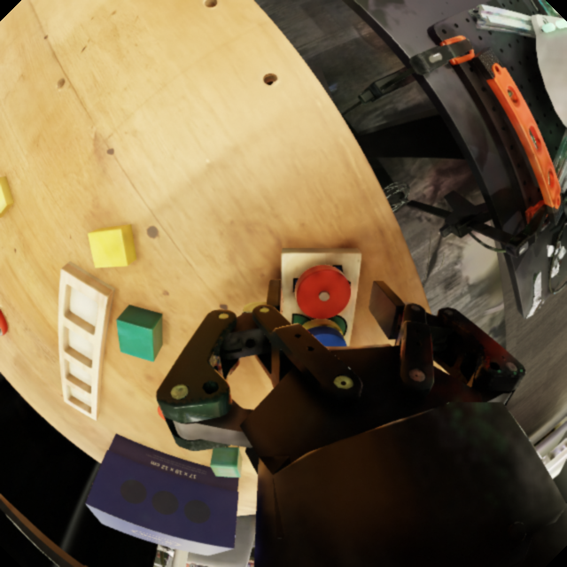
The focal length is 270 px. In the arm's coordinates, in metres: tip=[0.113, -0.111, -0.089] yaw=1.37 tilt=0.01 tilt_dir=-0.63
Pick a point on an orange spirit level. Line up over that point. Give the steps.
Orange spirit level: pixel (523, 130)
Spot straight below the gripper: (325, 286)
Error right in the image ≈ 0.224 m
Error up in the image ≈ 0.157 m
Image right, in the arm's axes = (cos(yaw), sin(yaw)) = (cos(1.37), sin(1.37)) = (0.199, 0.980)
Image up, in the arm's axes = (-sin(yaw), cos(yaw)) = (-0.980, 0.199)
Move = error right × image right + error up × image up = 0.224 × (0.199, 0.980) + 0.157 × (-0.980, 0.199) = (-0.109, 0.251) m
New position = tip + move = (0.113, -0.111) + (-0.109, 0.251) = (0.004, 0.140) m
Distance to move = √((-0.109)² + 0.251²) = 0.274 m
Lined up to begin with (within 0.02 m)? 0.274 ≥ 0.02, so no
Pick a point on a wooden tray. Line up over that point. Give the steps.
Wooden tray: pixel (82, 378)
Spot straight below the gripper: (325, 286)
Error right in the image ≈ -0.257 m
Error up in the image ≈ -0.127 m
Image right, in the arm's axes = (cos(yaw), sin(yaw)) = (cos(1.37), sin(1.37)) = (0.199, 0.980)
Image up, in the arm's axes = (-sin(yaw), cos(yaw)) = (-0.980, 0.199)
Move = error right × image right + error up × image up = -0.257 × (0.199, 0.980) + (-0.127) × (-0.980, 0.199) = (0.073, -0.277) m
New position = tip + move = (0.113, -0.111) + (0.073, -0.277) = (0.186, -0.388) m
Distance to move = √(0.073² + (-0.277)²) = 0.286 m
Lined up to begin with (within 0.02 m)? 0.286 ≥ 0.02, so no
